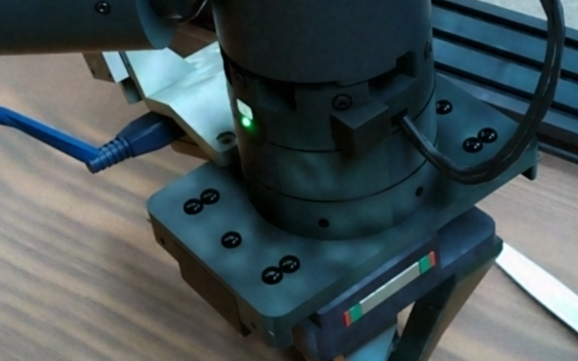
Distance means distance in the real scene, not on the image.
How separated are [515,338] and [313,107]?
6.56 inches

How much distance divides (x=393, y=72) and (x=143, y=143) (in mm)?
124

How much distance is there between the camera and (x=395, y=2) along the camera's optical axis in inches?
12.18

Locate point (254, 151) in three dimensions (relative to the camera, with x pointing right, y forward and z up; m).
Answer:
(-0.009, 0.347, 0.008)

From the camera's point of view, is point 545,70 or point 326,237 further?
point 326,237

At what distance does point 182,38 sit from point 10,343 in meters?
0.191

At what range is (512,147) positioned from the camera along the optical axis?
315 mm

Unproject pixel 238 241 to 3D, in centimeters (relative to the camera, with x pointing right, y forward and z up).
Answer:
(-1.4, 35.8, -1.7)

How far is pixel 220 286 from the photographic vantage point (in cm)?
35.3

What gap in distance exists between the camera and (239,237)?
14.12 inches

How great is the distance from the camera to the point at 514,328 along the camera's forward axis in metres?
0.457

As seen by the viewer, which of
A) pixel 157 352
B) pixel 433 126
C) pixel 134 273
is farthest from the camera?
pixel 134 273

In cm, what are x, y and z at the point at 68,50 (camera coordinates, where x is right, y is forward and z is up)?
(-5.7, 32.8, 3.4)

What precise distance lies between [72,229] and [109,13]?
0.219 meters

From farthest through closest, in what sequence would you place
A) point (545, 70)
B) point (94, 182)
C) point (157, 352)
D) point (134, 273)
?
point (94, 182) > point (134, 273) > point (157, 352) > point (545, 70)

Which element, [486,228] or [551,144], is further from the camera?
[551,144]

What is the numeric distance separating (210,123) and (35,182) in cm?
17.4

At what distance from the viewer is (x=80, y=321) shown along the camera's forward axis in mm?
479

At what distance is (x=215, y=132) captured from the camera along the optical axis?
385mm

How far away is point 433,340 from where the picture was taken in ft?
1.358

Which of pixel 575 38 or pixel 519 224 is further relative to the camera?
pixel 575 38

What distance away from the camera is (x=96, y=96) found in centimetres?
57.9

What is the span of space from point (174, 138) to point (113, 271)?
0.093 meters
